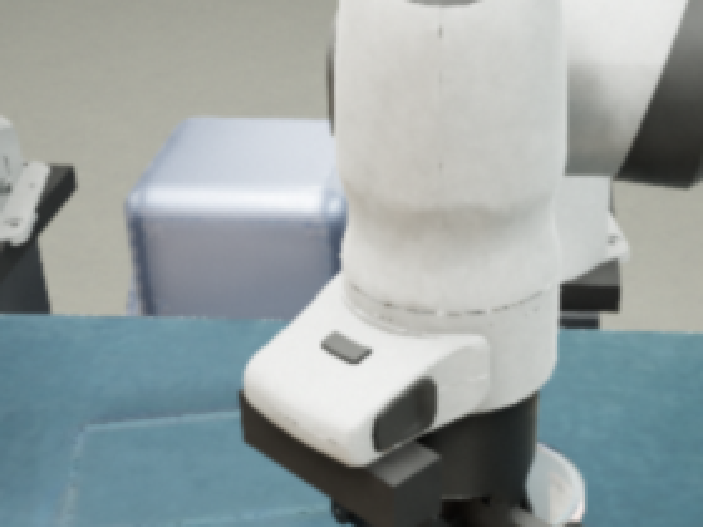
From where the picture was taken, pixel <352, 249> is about 48.1 centimetres away.
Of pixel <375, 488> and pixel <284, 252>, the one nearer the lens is pixel <375, 488>.
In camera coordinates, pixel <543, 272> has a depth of 47.2 centimetres.
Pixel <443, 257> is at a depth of 45.4 centimetres.
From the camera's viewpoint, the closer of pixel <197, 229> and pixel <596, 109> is pixel <596, 109>.
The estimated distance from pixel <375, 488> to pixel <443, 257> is 8.8 centimetres.
